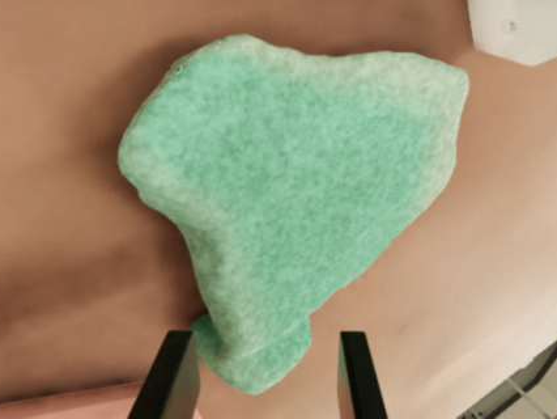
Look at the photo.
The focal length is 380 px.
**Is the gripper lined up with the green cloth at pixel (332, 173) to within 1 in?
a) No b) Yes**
a

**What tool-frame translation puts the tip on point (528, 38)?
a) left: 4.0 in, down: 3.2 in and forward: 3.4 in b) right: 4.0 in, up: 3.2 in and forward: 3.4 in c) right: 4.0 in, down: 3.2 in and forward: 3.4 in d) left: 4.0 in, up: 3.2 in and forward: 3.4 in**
b

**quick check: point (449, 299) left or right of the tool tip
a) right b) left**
a

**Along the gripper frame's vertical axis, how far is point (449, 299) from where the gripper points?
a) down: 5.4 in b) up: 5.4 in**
a

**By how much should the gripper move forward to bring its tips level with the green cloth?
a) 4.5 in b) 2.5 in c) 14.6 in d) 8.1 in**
b

